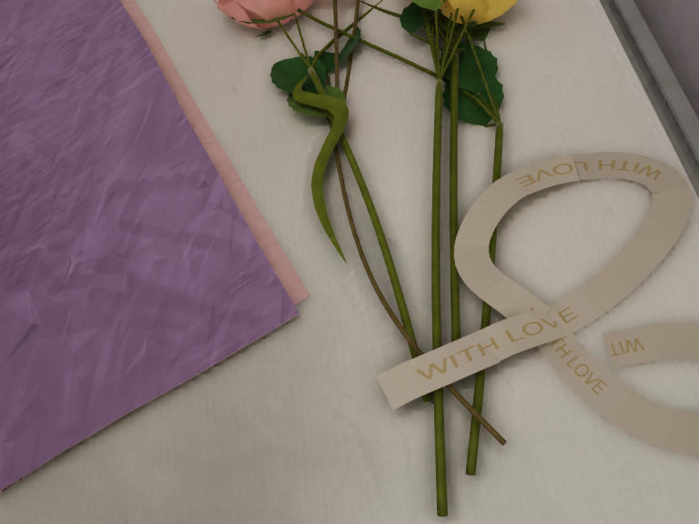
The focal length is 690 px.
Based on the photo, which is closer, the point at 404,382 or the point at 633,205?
the point at 404,382

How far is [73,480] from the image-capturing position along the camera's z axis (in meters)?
0.41

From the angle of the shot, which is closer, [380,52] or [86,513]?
[86,513]

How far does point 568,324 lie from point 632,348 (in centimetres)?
3.6

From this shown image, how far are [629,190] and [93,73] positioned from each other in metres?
0.46

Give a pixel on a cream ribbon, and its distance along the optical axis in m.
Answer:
(653, 246), 0.403 m

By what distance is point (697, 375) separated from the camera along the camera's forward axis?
36.2 centimetres

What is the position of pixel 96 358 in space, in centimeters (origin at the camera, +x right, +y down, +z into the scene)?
(-16.5, 6.3, 45.1)

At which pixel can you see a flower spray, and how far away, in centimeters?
(245,15), 57.6 centimeters

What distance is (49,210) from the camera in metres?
0.54

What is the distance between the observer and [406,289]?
0.43 meters

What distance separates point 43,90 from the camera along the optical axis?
621 millimetres

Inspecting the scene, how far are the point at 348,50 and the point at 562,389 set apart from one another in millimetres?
319

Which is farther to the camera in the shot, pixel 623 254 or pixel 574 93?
pixel 574 93

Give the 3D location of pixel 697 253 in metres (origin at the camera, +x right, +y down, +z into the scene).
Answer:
(0.201, -0.005, 0.399)

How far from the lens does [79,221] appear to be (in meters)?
0.52

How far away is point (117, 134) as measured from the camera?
56.6 centimetres

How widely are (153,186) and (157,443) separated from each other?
203mm

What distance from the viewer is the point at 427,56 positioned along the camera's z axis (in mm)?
538
